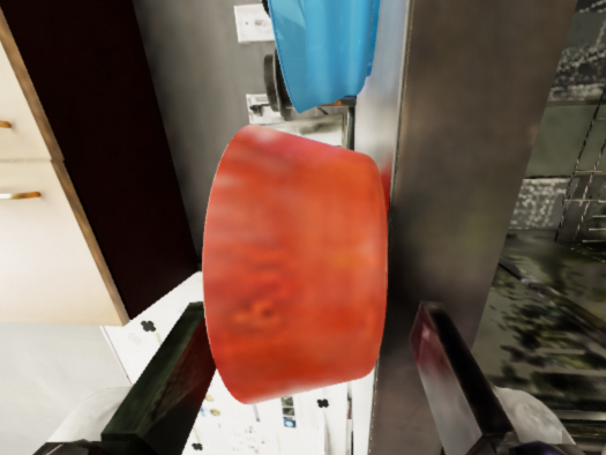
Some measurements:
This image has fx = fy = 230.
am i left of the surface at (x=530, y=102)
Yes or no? Yes.
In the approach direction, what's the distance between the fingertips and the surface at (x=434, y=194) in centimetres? The fingertips would draw even with the surface at (x=434, y=194) after a forward move of 1.1cm.
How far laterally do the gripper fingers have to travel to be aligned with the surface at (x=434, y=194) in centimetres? Centering the tool tip on the surface at (x=434, y=194) calls for a sideways translation of 3.7cm right.
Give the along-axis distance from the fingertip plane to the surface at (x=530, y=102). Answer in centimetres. Only counting the approach direction, the surface at (x=530, y=102) is forward of the fingertip plane by 1.4cm.
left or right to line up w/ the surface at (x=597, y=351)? With the gripper as reference, the surface at (x=597, y=351) sits to the right.
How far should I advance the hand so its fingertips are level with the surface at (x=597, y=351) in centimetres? Measured along the approach axis, the fingertips are short of the surface at (x=597, y=351) by 10.7cm.
